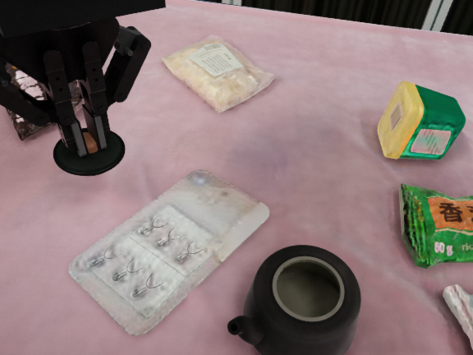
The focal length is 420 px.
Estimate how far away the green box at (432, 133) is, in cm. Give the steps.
Physical span ≈ 8.4 cm
Edges: (427, 159), (442, 93)
Apparent span = √((442 - 427)² + (159 - 93)²) = 68 px
Depth = focal length × physical span / apparent span = 420 × 8.4 / 68 = 51.9 cm
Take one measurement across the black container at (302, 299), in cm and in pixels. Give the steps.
Physical span ≈ 9.2 cm
Edges: (253, 280), (354, 336)
Apparent span = √((354 - 253)² + (336 - 280)²) = 115 px
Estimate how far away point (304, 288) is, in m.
0.394
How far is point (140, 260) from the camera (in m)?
0.388
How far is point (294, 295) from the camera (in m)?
0.388
